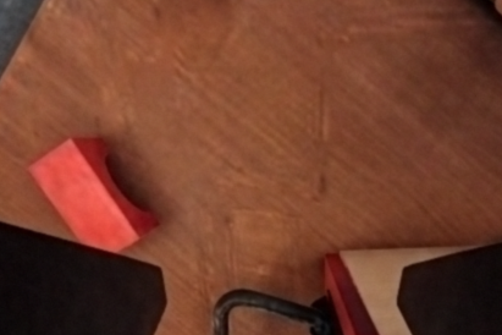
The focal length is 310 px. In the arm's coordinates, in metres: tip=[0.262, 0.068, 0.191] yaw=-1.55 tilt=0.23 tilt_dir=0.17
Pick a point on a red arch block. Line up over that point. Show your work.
Red arch block: at (78, 204)
Spot straight below the gripper: (282, 199)
Gap right in the image ≈ -0.104 m
Gap up in the image ≈ 0.003 m
Image right, in the arm's axes = (cos(yaw), sin(yaw)) = (cos(-1.55), sin(-1.55)) = (0.021, -1.000)
Image up, in the arm's axes = (-sin(yaw), cos(yaw)) = (1.000, 0.021)
Move = gap right * image right + gap up * image up = -0.104 * (0.021, -1.000) + 0.003 * (1.000, 0.021) = (0.001, 0.104) m
Goal = tip + move = (0.262, 0.068) + (0.001, 0.104) = (0.263, 0.172) m
Distance to move = sqrt(0.001^2 + 0.104^2) = 0.104 m
Already lined up (within 0.02 m)? 0.104 >= 0.02, so no
